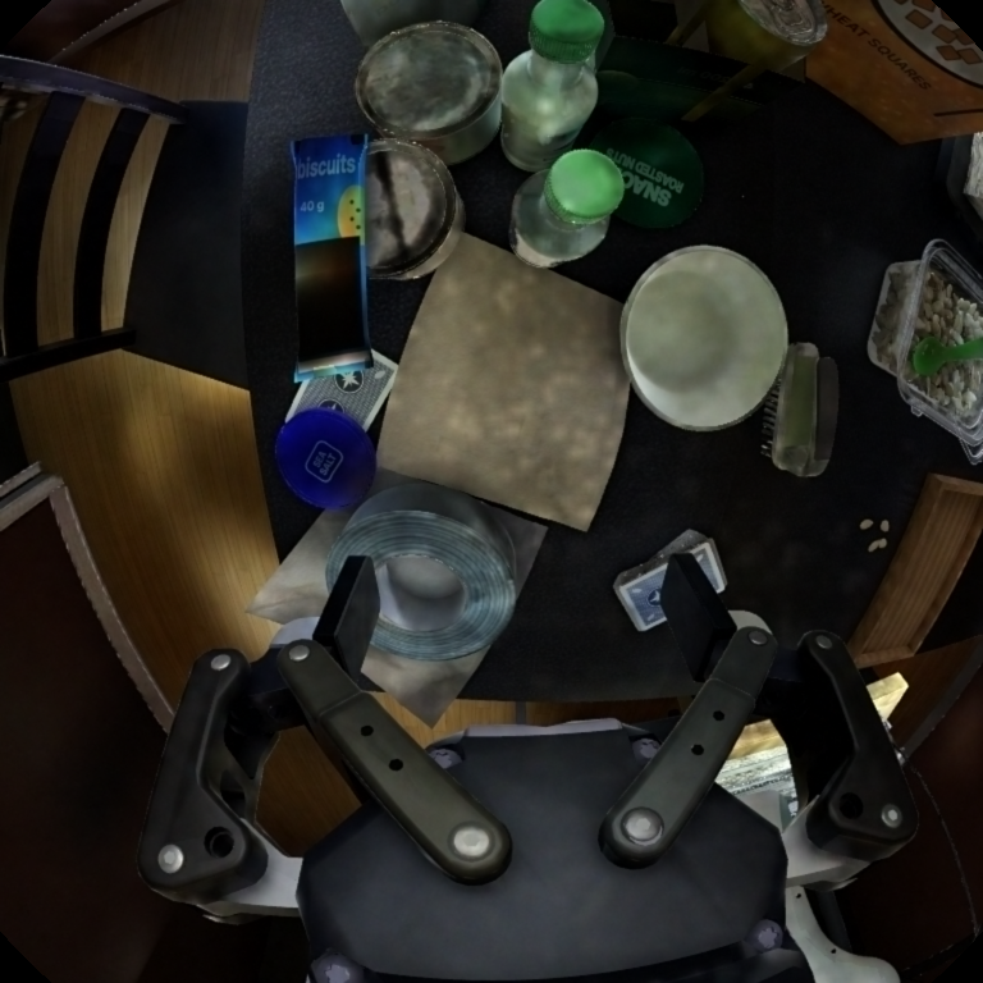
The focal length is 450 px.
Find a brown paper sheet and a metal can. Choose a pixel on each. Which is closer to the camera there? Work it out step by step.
Brown paper sheet: at (540, 366), depth ≈ 31.2 cm
Metal can: at (448, 92), depth ≈ 18.4 cm
Depths: 18.4 < 31.2
Answer: metal can
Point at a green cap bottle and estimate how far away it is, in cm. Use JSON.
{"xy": [530, 225], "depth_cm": 18.0}
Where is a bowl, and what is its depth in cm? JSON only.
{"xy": [671, 344], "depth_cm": 29.6}
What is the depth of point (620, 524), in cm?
36.9
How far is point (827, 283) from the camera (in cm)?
27.2
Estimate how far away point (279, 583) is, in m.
0.38
